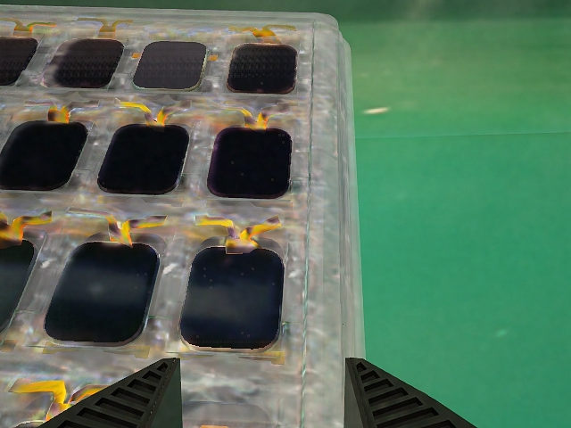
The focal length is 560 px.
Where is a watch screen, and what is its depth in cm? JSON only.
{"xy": [116, 313], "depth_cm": 20.4}
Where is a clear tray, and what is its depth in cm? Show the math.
Position in the image: (326, 209)
Edge pixels: (6, 216), (358, 216)
Apparent size = 358 - 6 = 352 px
Actual size ≈ 14.6 cm
Distance = focal length · actual size / apparent size = 560 · 14.6 / 352 = 23.2 cm
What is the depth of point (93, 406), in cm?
11.9
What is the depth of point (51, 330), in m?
0.199
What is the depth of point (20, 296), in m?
0.209
